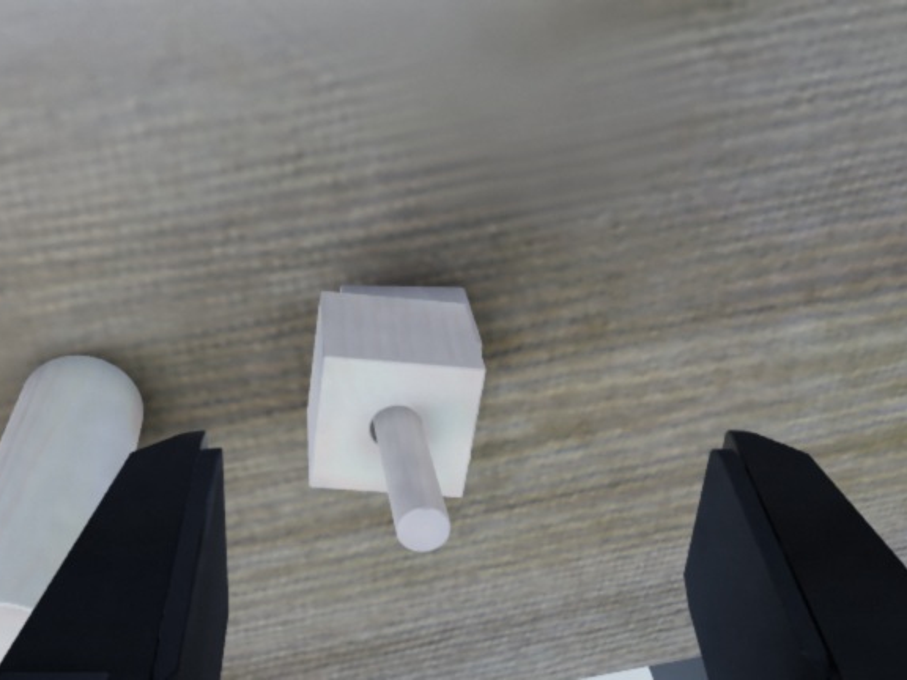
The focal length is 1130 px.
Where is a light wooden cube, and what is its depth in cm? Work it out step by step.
Pixel: (370, 332)
Edge pixels: (310, 388), (480, 403)
Size in pixels = sqrt((480 - 310)^2 + (403 - 388)^2) = 171 px
True size ≈ 3.4 cm
Depth = focal length * true size / size in pixels = 1130 * 3.4 / 171 = 22.5 cm
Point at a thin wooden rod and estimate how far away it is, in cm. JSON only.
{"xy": [424, 521], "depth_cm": 18.4}
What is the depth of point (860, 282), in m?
0.276
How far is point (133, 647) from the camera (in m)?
0.096
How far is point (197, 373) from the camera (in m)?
0.275
